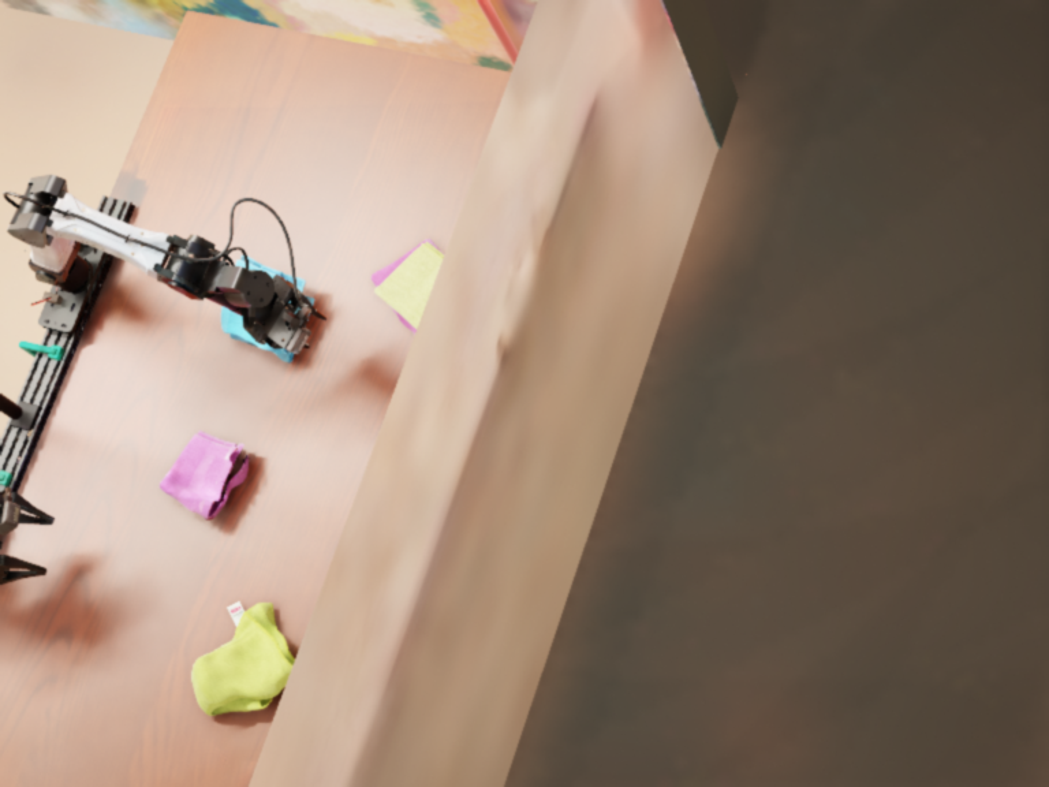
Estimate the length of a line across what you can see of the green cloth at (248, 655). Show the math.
True span ≈ 15.6 cm
Edge pixels: (191, 678), (285, 641)
Span in pixels = √((285 - 191)² + (678 - 641)²) = 101 px
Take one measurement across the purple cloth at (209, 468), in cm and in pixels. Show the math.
True span ≈ 12.7 cm
Edge pixels: (184, 505), (229, 442)
Span in pixels = √((229 - 184)² + (505 - 442)²) = 77 px
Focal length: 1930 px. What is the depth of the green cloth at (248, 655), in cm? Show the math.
Distance = focal length · true span / span in pixels = 1930 · 15.6 / 101 = 298.1 cm
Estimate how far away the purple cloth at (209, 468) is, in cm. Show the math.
Distance = focal length · true span / span in pixels = 1930 · 12.7 / 77 = 318.3 cm
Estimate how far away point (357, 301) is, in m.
3.217
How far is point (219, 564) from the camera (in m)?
3.127
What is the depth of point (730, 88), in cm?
391.3
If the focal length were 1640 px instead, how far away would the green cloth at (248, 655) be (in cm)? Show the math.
Distance = focal length · true span / span in pixels = 1640 · 15.6 / 101 = 253.3 cm
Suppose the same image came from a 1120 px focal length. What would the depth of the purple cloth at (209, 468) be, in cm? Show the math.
Distance = focal length · true span / span in pixels = 1120 · 12.7 / 77 = 184.7 cm
